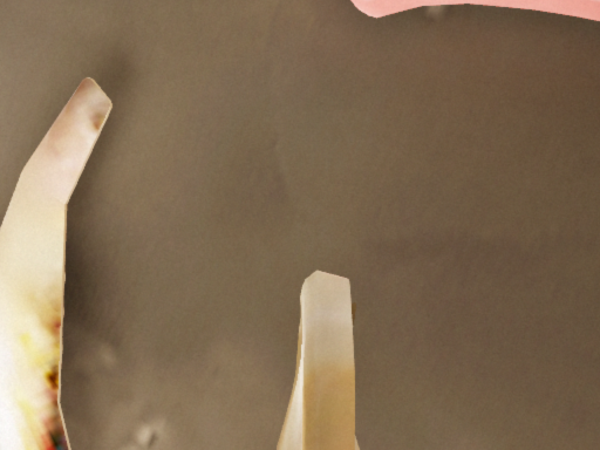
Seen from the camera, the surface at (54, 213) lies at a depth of 13.6 cm.
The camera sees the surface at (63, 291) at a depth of 13.7 cm.
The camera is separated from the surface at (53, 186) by 13.5 cm.
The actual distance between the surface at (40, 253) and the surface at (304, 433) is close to 8.3 cm.
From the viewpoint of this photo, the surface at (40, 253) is 13.6 cm away.
